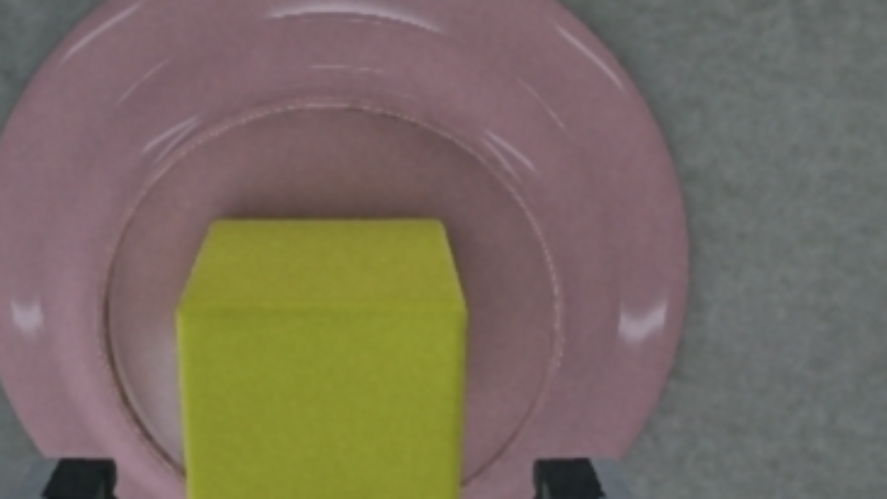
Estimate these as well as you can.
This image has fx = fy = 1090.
<question>Give me the in-plane correction for aiming the gripper at the yellow block. Answer in centimeters.</question>
<answer>Left 0.5 centimeters, up 0.9 centimeters</answer>
<question>how far in front of the tool tip is the yellow block, along the approach
Answer in centimeters.</question>
<answer>2.2 centimeters</answer>
<question>Where does the surface at [129, 413] sit laterally compared with the fingertips? Answer in centimeters.</question>
<answer>Left 5.4 centimeters</answer>
<question>Advance the TCP 13 centimeters along its approach direction: would it remain short of the surface at [129, 413]?</question>
<answer>No</answer>
<question>What's the approach distance from the fingertips to the surface at [328, 471]? Answer in centimeters.</question>
<answer>2.2 centimeters</answer>
